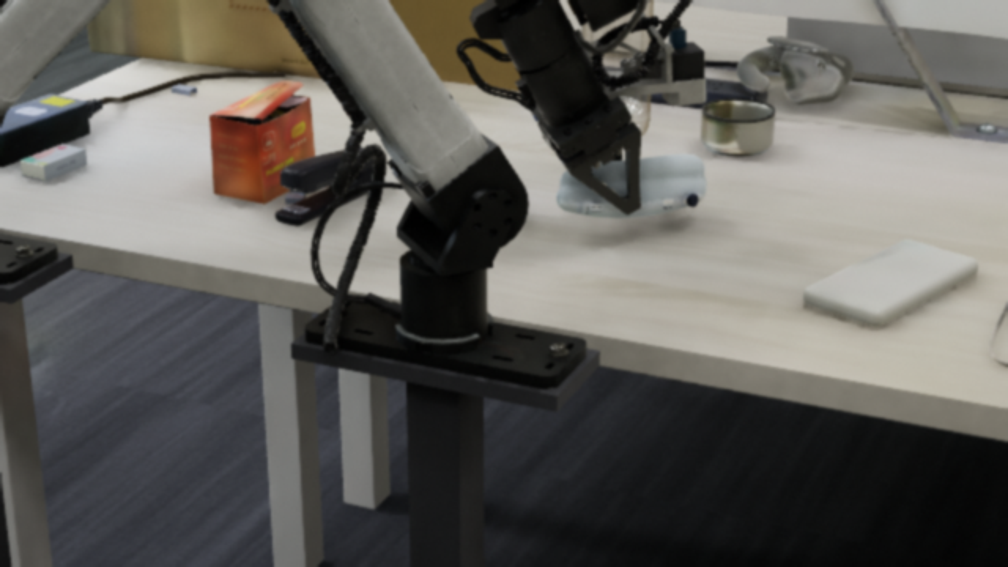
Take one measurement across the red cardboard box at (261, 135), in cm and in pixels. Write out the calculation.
Real size ≈ 10.8 cm
Endpoints: (259, 91), (265, 204)
Size in pixels = √((265 − 259)² + (204 − 91)²) = 113 px
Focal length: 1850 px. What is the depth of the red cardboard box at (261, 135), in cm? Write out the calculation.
Distance from the camera = focal length × real size ÷ size in pixels = 1850 × 10.8 ÷ 113 = 176.8 cm
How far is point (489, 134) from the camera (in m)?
1.840
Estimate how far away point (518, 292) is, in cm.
147.3
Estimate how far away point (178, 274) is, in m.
1.542
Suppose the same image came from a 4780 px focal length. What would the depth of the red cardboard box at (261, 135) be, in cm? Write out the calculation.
Distance from the camera = focal length × real size ÷ size in pixels = 4780 × 10.8 ÷ 113 = 456.8 cm
